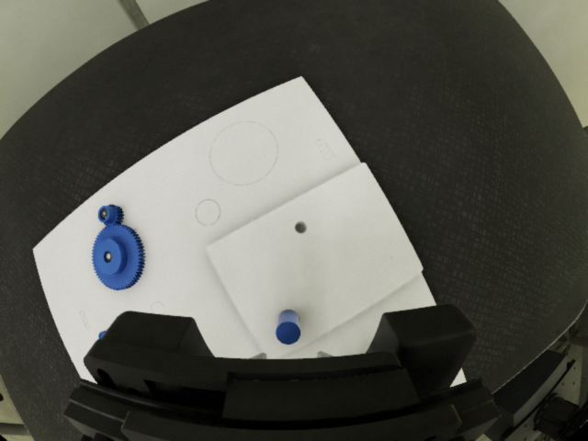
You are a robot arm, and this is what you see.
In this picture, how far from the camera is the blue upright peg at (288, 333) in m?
0.156 m
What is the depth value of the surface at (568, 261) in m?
0.222 m
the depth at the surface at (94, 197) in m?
0.215 m
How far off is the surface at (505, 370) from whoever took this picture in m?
0.199 m
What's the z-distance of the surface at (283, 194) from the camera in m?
0.218 m
